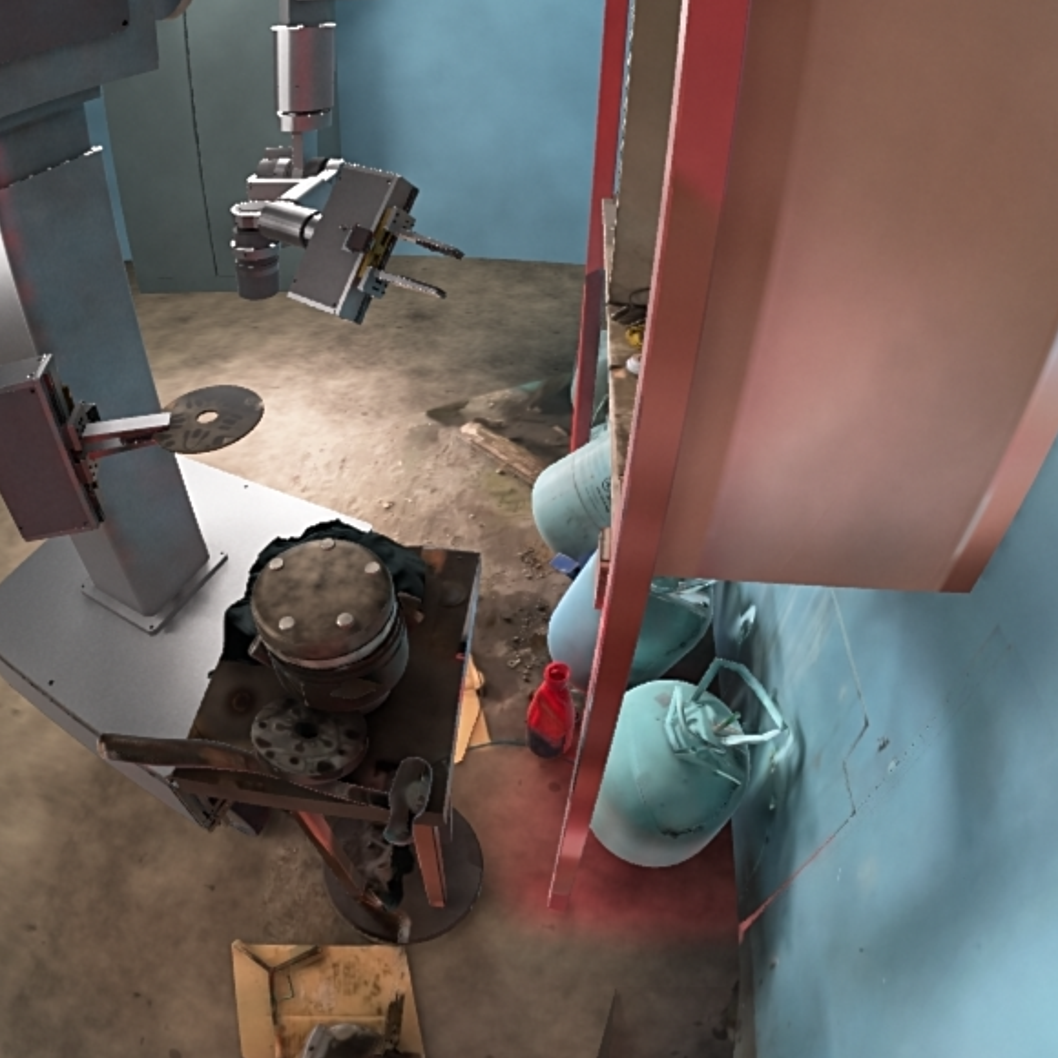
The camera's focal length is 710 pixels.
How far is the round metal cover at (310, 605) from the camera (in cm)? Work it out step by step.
Actual size ≈ 11.6 cm
Edge pixels: (255, 620), (393, 585)
Size in pixels = √((393 - 255)² + (620 - 585)²) = 142 px
Depth = focal length · actual size / size in pixels = 710 · 11.6 / 142 = 58.0 cm
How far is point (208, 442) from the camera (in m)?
0.540
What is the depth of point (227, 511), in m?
1.115
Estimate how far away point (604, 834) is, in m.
1.001
